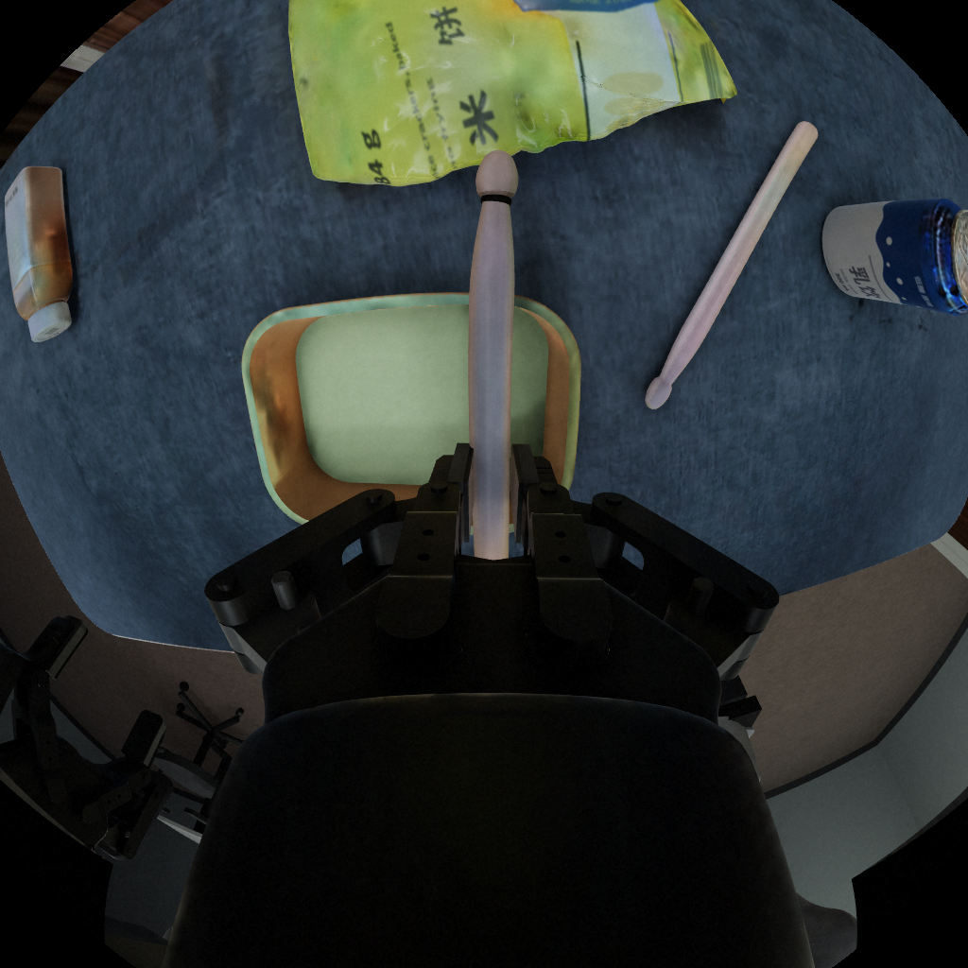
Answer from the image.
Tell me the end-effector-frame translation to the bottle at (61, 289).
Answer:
Left by 340 mm, up by 127 mm, forward by 76 mm.
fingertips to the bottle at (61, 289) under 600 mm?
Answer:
Yes.
